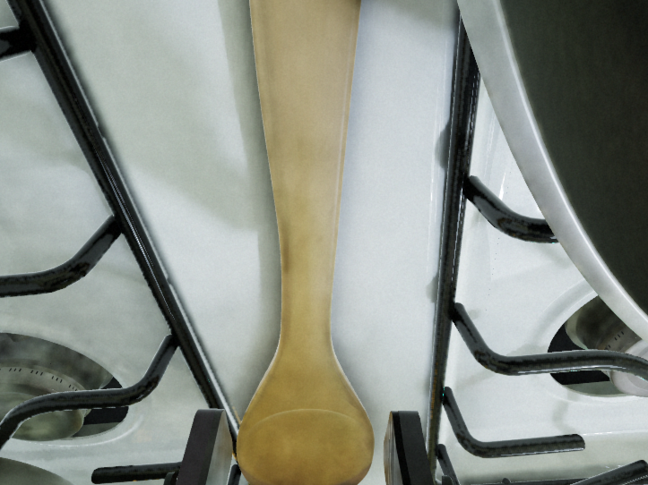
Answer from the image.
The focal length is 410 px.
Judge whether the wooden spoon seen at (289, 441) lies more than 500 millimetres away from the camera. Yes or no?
no

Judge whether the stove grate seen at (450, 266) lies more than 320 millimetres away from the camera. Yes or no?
no

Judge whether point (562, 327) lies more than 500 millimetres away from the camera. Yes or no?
no

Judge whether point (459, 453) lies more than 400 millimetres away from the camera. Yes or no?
no

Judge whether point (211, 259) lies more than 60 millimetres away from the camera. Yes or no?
yes

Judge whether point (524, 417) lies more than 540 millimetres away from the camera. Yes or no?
no

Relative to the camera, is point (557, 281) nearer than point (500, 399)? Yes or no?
yes

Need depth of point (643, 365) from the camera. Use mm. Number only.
140

